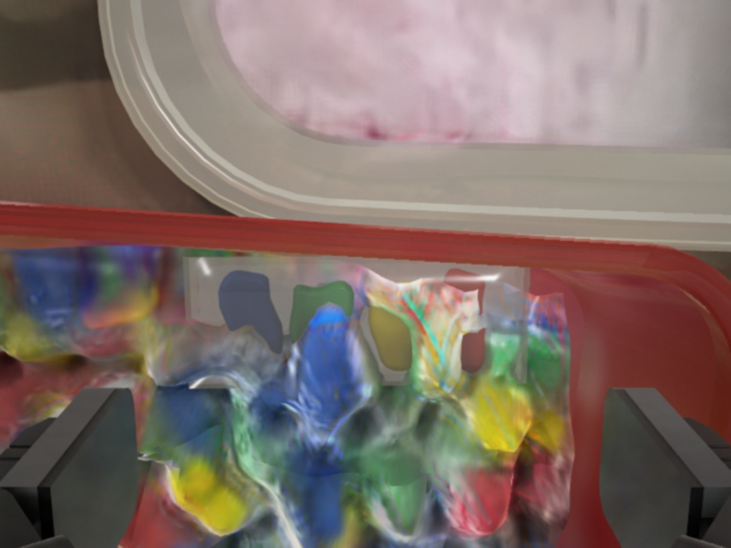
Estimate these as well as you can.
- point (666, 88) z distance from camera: 19.0 cm
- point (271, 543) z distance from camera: 20.6 cm
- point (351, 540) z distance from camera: 19.8 cm
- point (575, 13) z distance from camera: 18.3 cm
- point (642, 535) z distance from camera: 12.3 cm
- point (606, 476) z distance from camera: 14.1 cm
